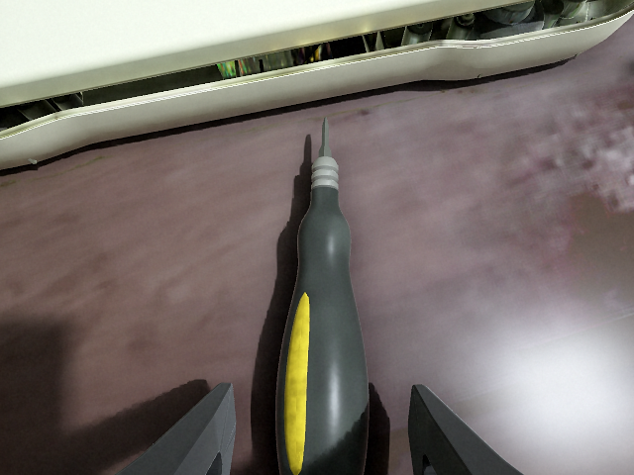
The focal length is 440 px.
Query: need to line up on the point at (x=631, y=138), how much each way
Result: 3.9 in to the right, then 2.0 in up.
Query: pointing line of jaws within 2 in of the point at (x=413, y=269)
Result: Yes.
Query: Test item: indicate whether the point at (x=1, y=158) is located left or right of the gripper.
Result: Left.
Query: Tell me the up/down offset of the point at (x=1, y=158) relative to the end effector's line of sight in the wrist image.
Result: 1.9 in up.
